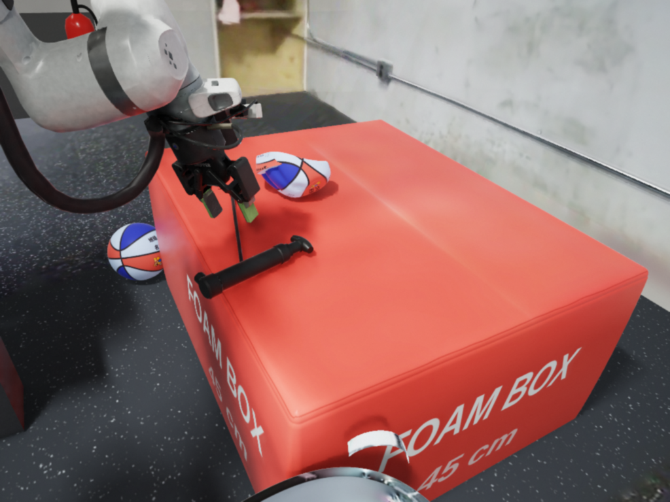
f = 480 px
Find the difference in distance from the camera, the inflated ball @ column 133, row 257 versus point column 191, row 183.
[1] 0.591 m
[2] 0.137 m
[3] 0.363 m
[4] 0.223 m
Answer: [1] 0.591 m
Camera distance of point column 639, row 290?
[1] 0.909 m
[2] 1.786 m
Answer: [1] 0.909 m
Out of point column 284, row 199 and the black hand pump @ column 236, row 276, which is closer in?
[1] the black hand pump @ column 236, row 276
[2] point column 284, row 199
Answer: [1] the black hand pump @ column 236, row 276
